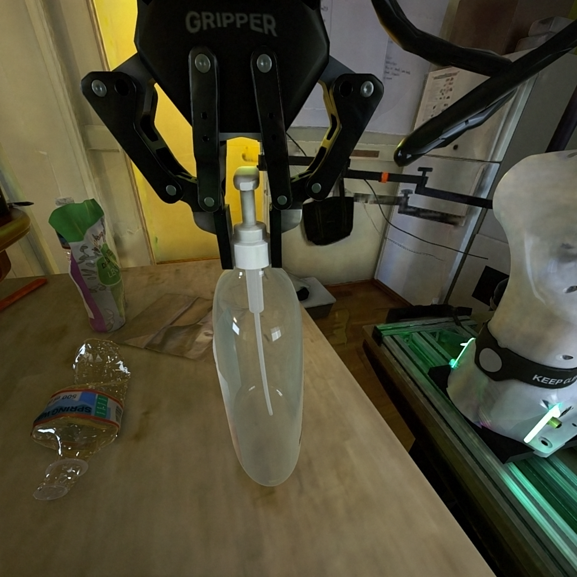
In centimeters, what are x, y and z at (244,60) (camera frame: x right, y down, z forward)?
(-1.9, -9.8, 11.2)

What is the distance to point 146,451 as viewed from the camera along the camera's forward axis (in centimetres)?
29.6

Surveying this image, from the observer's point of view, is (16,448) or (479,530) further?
(479,530)

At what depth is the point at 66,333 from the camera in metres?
0.457

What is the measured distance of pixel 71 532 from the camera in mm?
234

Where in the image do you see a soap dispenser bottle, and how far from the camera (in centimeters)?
(241, 306), 15.9 centimeters

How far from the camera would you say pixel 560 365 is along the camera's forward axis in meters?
0.337

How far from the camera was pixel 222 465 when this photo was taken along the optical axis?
0.287 m

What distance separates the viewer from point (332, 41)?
152.9cm

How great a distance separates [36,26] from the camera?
1.147 metres

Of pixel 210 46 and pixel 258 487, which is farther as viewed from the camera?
pixel 258 487

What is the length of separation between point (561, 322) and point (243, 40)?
43.1 centimetres

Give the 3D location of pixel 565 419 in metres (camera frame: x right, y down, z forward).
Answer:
(0.448, 0.213, 0.421)

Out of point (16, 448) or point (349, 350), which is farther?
point (349, 350)

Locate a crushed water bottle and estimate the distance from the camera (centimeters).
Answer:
(106, 377), 36.1 centimeters

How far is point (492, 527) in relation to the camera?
37.7 centimetres

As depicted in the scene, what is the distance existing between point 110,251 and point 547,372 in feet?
2.271

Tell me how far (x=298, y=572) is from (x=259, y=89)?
1.127 ft

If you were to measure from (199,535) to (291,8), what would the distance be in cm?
37.1
